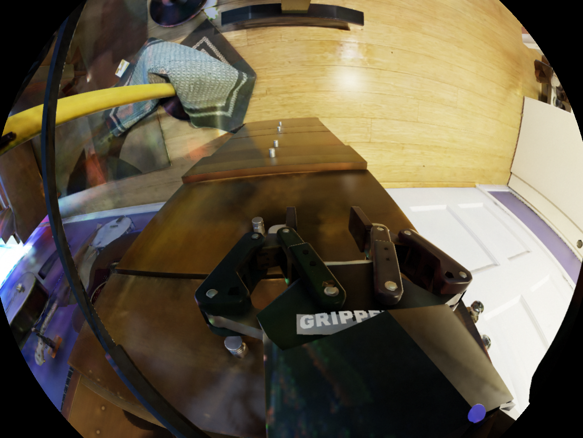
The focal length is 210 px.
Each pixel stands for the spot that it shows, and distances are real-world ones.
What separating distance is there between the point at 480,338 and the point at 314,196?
9.73 inches

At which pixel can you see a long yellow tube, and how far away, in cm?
[93,103], 28.3 cm

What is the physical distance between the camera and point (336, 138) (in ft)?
1.837

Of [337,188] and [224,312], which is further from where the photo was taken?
[337,188]

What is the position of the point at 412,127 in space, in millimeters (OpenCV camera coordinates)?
(697, -522, 974)

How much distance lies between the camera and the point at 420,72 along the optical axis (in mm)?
782

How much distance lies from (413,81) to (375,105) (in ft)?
0.934

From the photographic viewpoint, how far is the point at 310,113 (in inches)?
37.45

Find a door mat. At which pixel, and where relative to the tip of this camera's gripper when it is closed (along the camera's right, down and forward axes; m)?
[204,92], offset (-0.419, -0.567, 0.585)

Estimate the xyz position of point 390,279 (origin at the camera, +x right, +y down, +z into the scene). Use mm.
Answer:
(41, 25, 77)

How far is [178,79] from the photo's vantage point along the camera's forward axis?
615 millimetres

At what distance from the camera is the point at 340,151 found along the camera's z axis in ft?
1.339

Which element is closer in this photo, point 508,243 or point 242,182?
point 242,182

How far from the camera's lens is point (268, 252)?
11.9 cm

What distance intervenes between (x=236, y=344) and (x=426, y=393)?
0.108 meters

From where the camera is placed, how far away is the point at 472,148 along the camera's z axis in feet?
3.307

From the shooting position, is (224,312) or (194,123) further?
(194,123)

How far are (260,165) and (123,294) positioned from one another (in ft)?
0.952

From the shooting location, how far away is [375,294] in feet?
0.247
